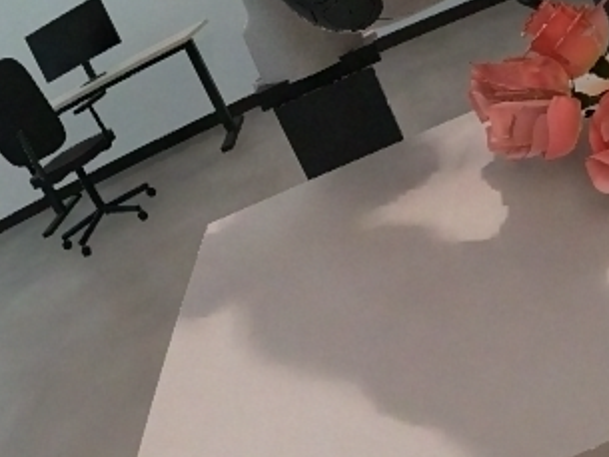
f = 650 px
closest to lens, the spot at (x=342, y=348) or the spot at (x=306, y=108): The spot at (x=342, y=348)
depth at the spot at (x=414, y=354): 12.5 in
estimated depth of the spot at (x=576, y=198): 14.4 in
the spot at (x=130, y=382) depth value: 79.2 in
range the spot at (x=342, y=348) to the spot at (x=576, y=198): 6.5 in
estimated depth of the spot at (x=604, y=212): 13.4 in
